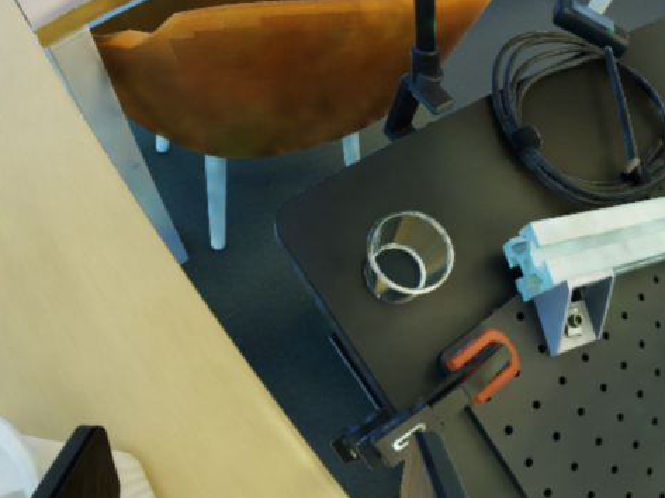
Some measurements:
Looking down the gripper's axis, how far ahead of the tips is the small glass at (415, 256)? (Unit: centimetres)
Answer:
Approximately 18.8 cm.
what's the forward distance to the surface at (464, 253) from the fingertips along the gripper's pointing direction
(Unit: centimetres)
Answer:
Approximately 20.1 cm.
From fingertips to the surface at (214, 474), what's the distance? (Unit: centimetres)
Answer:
Approximately 18.9 cm.
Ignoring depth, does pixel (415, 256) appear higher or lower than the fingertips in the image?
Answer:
Higher.
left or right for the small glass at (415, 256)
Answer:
Right.
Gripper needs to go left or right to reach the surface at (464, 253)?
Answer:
Right.
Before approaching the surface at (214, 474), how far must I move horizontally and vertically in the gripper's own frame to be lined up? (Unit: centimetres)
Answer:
Left by 4.2 cm, down by 12.6 cm.
